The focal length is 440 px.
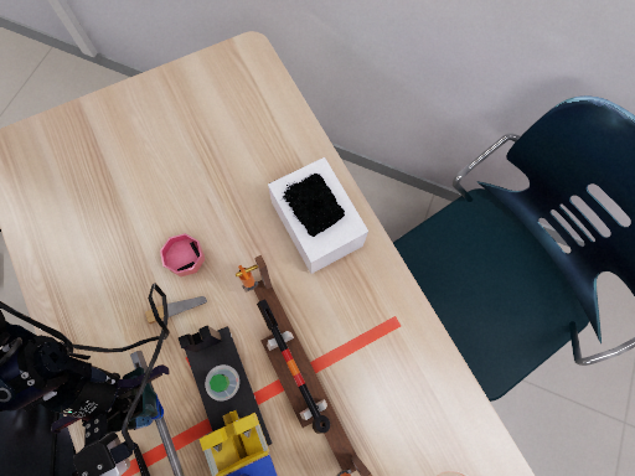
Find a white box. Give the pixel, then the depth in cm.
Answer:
[325, 252], 69.0 cm

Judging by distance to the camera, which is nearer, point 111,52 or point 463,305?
point 463,305

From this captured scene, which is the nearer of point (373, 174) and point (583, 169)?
point (583, 169)

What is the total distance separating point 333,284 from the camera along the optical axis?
0.756 metres

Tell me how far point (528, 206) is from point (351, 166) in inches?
26.96

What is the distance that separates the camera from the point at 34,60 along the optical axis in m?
1.709

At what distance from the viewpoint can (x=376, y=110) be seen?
1.303 metres

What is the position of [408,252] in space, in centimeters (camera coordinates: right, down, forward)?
(24.1, 3.8, 115.1)

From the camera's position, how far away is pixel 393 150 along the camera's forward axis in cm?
145.9

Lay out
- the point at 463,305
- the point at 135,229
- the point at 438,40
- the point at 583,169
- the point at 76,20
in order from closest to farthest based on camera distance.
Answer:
the point at 135,229
the point at 583,169
the point at 438,40
the point at 463,305
the point at 76,20

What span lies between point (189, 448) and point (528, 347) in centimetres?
83.7

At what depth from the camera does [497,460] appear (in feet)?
2.230

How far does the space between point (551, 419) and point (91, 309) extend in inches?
53.80

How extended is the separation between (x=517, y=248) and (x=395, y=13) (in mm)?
671

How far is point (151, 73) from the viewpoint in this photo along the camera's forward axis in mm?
875

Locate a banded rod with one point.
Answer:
(275, 332)

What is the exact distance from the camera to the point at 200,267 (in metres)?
0.756

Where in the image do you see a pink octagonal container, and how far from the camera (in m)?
(173, 253), 0.757 m

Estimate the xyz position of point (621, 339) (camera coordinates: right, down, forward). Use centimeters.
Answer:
(102.1, 33.9, 146.3)

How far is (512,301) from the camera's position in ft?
3.676
